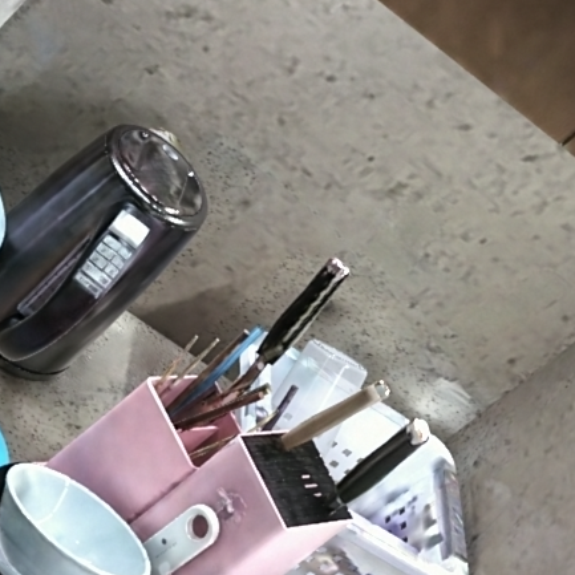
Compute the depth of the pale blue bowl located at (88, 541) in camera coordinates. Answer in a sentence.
The distance from the camera to the pale blue bowl located at (88, 541) is 6.1 ft.
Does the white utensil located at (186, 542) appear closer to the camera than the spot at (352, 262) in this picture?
yes
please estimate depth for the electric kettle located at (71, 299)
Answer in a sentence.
Relative to the camera, the electric kettle located at (71, 299) sits at a depth of 6.2 ft.
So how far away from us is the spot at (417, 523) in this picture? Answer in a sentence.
The camera's distance to the spot at (417, 523) comes out to 7.3 ft.
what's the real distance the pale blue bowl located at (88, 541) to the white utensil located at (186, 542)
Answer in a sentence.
As the crow flies, the pale blue bowl located at (88, 541) to the white utensil located at (186, 542) is 0.3 ft.
